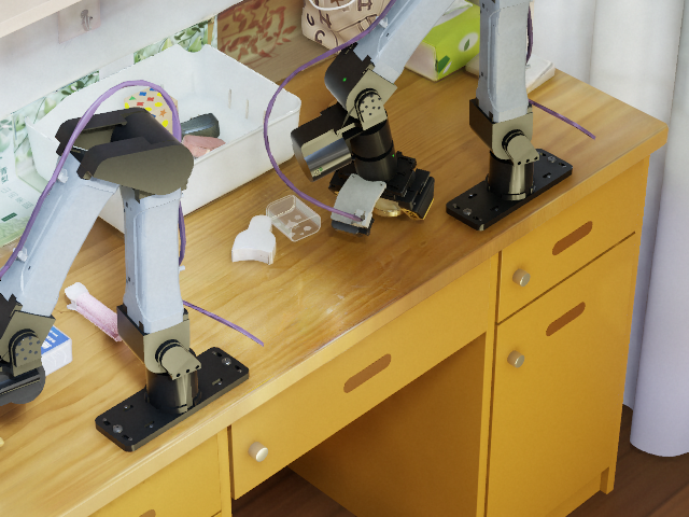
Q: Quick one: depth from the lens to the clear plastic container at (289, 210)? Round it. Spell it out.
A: Two hundred seventy-four centimetres
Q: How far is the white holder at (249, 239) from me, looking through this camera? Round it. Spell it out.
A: Two hundred seventy-one centimetres
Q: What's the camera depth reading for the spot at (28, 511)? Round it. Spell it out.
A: Two hundred thirty-three centimetres
